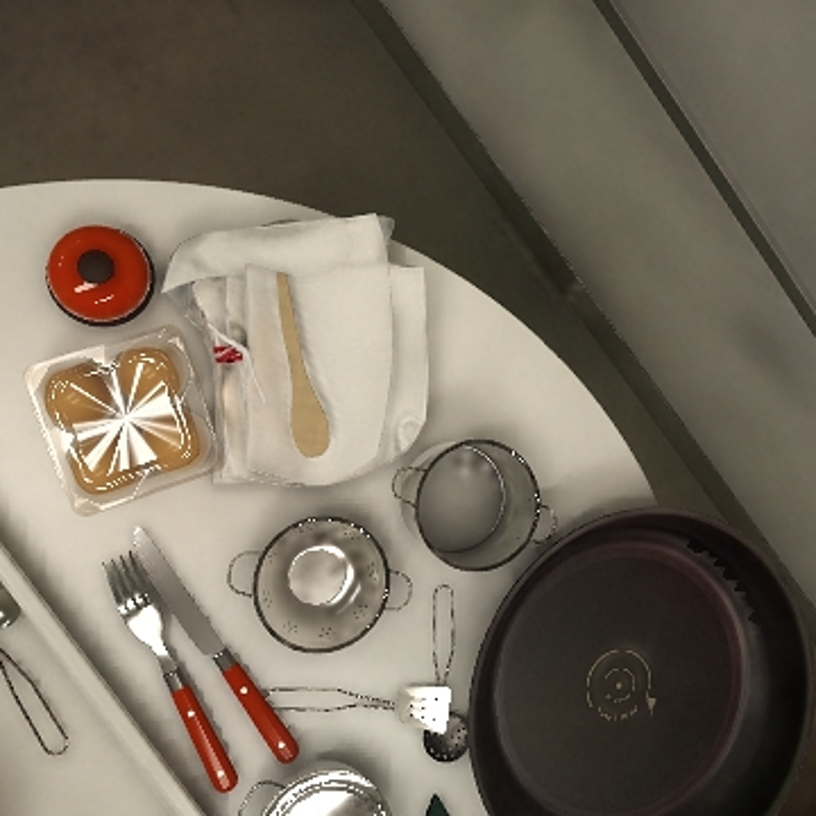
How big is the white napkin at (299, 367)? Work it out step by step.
Actual size ≈ 19.2 cm
Edges: (289, 220), (308, 484)
Size in pixels = √((308 − 289)² + (484 − 220)²) = 265 px
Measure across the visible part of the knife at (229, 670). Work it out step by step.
Actual size ≈ 20.5 cm
Edges: (134, 536), (294, 761)
Size in pixels = √((294 − 134)² + (761 − 536)²) = 276 px
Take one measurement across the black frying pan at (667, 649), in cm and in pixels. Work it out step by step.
Actual size ≈ 29.5 cm
Edges: (476, 661), (813, 661)
Size in pixels = 813 − 476 = 337 px
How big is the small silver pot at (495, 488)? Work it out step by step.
Actual size ≈ 10.2 cm
Edges: (440, 444), (503, 564)
Size in pixels = √((503 − 440)² + (564 − 444)²) = 136 px
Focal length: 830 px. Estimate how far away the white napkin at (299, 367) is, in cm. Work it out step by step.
Distance from the camera = focal length × actual size ÷ size in pixels = 830 × 19.2 ÷ 265 = 60.1 cm
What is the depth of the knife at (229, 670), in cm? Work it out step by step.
Distance from the camera = focal length × actual size ÷ size in pixels = 830 × 20.5 ÷ 276 = 61.6 cm
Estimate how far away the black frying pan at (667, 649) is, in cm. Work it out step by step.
Distance from the camera = focal length × actual size ÷ size in pixels = 830 × 29.5 ÷ 337 = 72.7 cm
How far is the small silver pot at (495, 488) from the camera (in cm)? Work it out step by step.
Distance from the camera = focal length × actual size ÷ size in pixels = 830 × 10.2 ÷ 136 = 62.2 cm
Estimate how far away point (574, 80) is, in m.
1.075
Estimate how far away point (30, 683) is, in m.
0.568
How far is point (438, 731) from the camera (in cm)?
65.8
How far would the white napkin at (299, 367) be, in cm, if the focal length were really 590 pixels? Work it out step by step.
Distance from the camera = focal length × actual size ÷ size in pixels = 590 × 19.2 ÷ 265 = 42.7 cm
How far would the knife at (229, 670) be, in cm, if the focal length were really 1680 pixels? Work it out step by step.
Distance from the camera = focal length × actual size ÷ size in pixels = 1680 × 20.5 ÷ 276 = 124.8 cm
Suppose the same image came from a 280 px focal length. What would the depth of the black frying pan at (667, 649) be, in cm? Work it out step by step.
Distance from the camera = focal length × actual size ÷ size in pixels = 280 × 29.5 ÷ 337 = 24.5 cm
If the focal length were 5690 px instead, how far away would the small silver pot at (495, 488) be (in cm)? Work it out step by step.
Distance from the camera = focal length × actual size ÷ size in pixels = 5690 × 10.2 ÷ 136 = 426.7 cm
